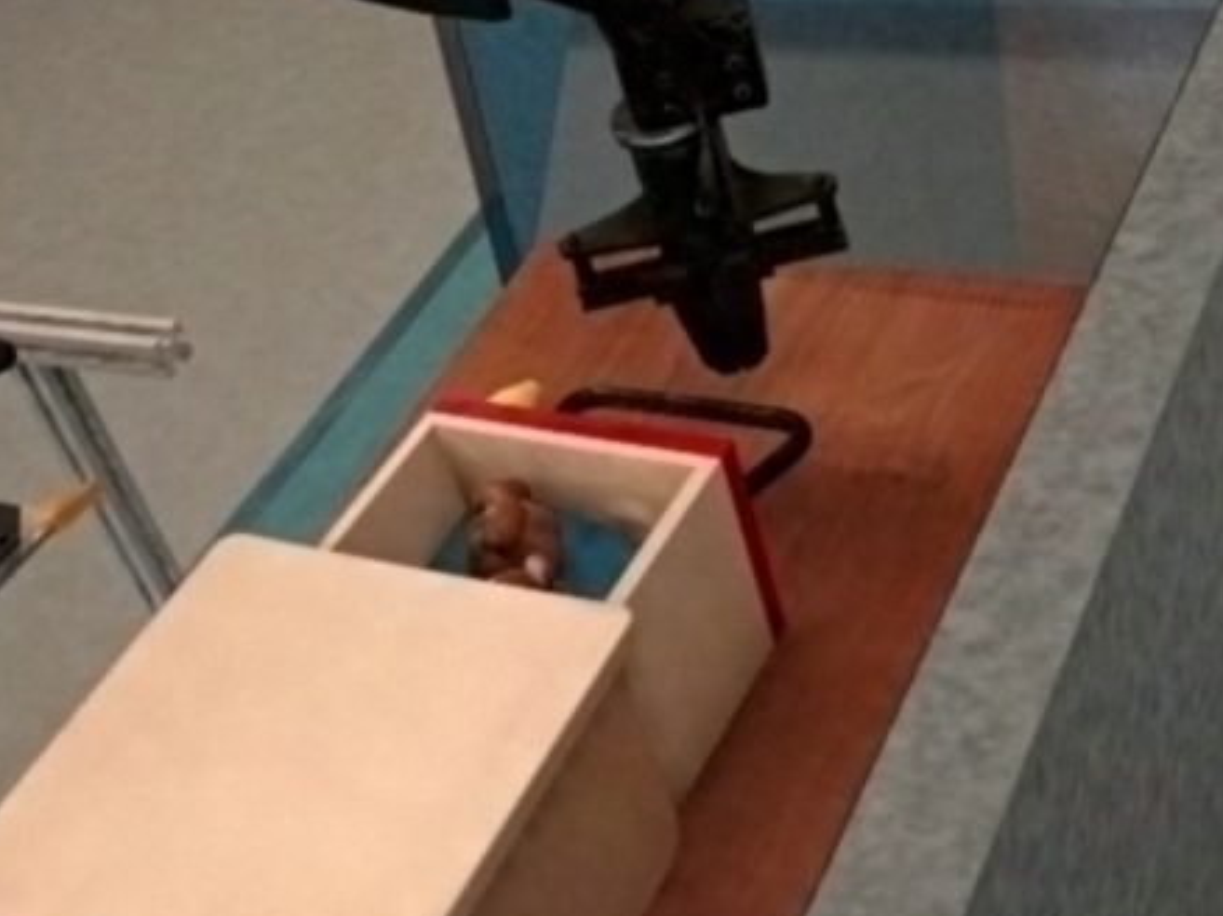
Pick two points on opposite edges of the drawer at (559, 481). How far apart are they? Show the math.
Real span: about 14.1 cm
Edges: (443, 396), (776, 640)
Apparent span = sqrt((776 - 443)^2 + (640 - 396)^2) = 413 px
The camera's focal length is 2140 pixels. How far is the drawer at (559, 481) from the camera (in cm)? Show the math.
Depth = focal length * real span / apparent span = 2140 * 14.1 / 413 = 73.1 cm
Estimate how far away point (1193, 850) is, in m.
0.381
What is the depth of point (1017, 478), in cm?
32.5
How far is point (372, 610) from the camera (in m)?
0.635
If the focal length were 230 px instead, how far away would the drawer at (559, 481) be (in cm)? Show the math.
Depth = focal length * real span / apparent span = 230 * 14.1 / 413 = 7.9 cm
